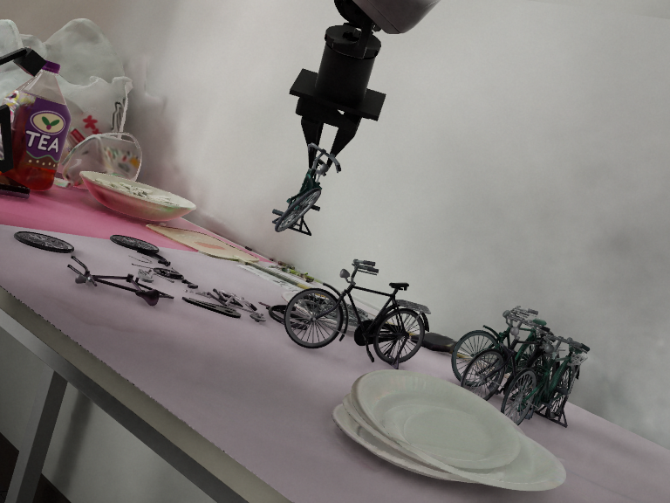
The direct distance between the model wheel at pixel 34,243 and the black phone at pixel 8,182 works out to 32.5 centimetres.
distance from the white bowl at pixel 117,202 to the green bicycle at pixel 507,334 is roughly 72.1 centimetres
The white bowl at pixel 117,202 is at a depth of 138.5 centimetres.
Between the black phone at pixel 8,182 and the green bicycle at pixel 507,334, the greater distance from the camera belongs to the black phone.
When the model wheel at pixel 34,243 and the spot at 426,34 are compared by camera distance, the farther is the spot at 426,34.
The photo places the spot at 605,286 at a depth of 105.4 centimetres.
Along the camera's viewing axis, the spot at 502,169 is 117.1 centimetres out.
